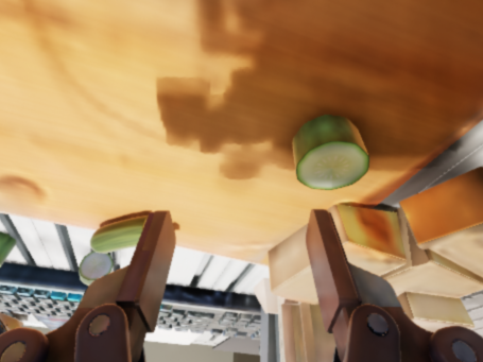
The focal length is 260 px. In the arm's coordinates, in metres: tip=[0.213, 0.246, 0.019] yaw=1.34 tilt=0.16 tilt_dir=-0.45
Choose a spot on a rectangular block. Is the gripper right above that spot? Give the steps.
Rectangular block: at (436, 220)
Going straight down, the gripper lands at: (244, 144)
Error right in the picture ≈ 0.120 m
Error up in the picture ≈ -0.044 m
Picture right, in the arm's axes = (cos(yaw), sin(yaw)) = (cos(1.34), sin(1.34)) = (0.229, 0.973)
Picture up, in the arm's axes = (-sin(yaw), cos(yaw)) = (-0.973, 0.229)
Move = error right · picture right + error up · picture up = 0.120 · (0.229, 0.973) + (-0.044) · (-0.973, 0.229) = (0.070, 0.107) m
Goal = tip + move = (0.213, 0.246) + (0.070, 0.107) = (0.283, 0.353) m
Length of the move = √(0.070² + 0.107²) = 0.128 m
Lined up (within 0.02 m)? 0.128 ≥ 0.02, so no
